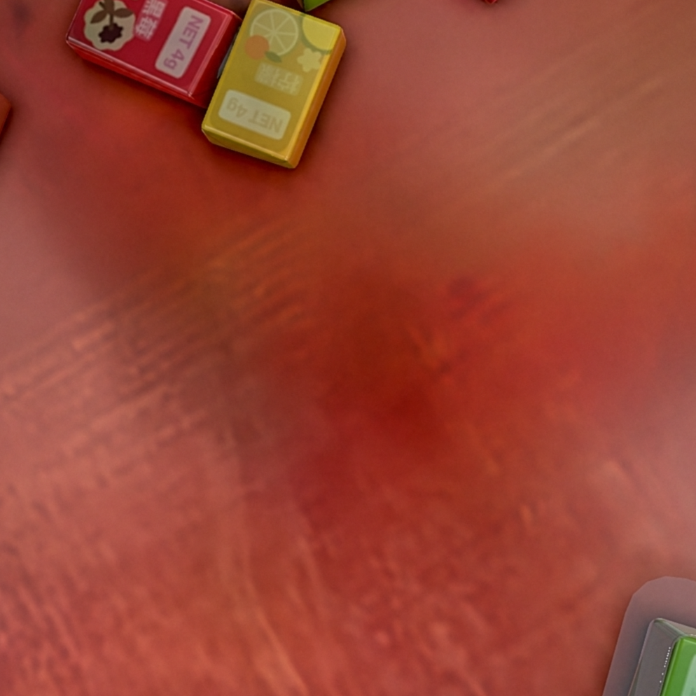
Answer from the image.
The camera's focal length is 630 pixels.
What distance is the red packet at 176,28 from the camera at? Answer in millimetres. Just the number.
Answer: 105
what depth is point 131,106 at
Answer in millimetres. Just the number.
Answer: 112
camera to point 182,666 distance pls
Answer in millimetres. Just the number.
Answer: 108
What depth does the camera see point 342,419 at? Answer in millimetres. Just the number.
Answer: 110
